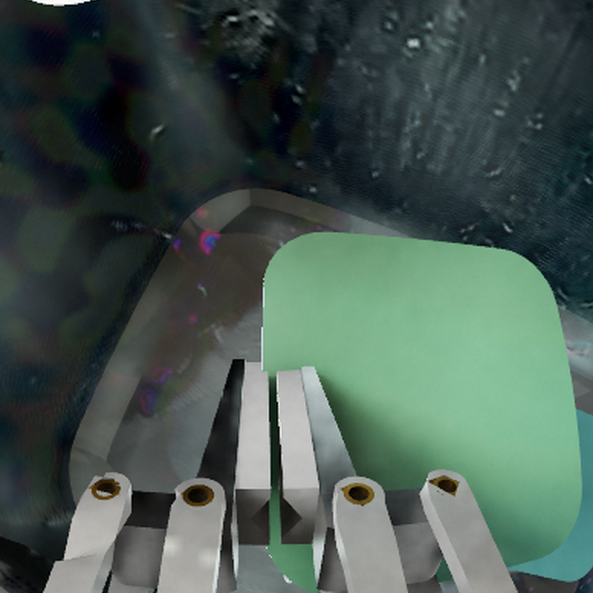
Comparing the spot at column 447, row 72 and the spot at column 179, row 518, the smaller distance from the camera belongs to the spot at column 179, row 518.
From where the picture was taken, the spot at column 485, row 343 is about 14.7 cm away.
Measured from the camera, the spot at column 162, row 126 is 22.5 cm away.
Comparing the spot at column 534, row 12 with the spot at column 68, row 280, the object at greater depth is the spot at column 68, row 280.
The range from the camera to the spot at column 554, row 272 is 25.2 cm.
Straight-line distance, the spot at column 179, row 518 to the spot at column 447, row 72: 20.9 cm.
